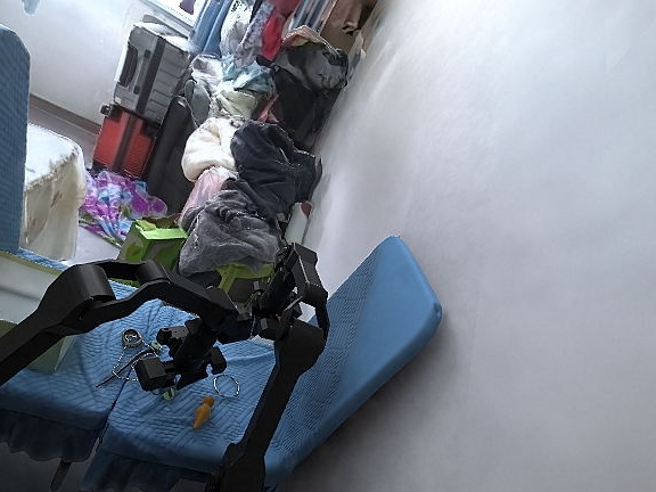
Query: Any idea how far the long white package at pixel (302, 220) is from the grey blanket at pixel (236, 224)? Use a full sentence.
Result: The distance separating the long white package at pixel (302, 220) and the grey blanket at pixel (236, 224) is roughly 14.8 inches.
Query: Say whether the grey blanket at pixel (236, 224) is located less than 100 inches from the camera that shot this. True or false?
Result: True
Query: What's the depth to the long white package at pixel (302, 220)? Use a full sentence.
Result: Along the camera's viewing axis, the long white package at pixel (302, 220) is 63.2 inches out.
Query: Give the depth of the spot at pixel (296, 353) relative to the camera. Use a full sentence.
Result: In this image, the depth of the spot at pixel (296, 353) is roughly 24.5 inches.
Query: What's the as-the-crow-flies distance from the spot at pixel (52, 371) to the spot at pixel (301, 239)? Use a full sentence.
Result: A string stretched from the spot at pixel (52, 371) to the spot at pixel (301, 239) would measure 39.8 inches.
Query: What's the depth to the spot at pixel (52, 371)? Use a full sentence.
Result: The camera sees the spot at pixel (52, 371) at a depth of 27.3 inches.
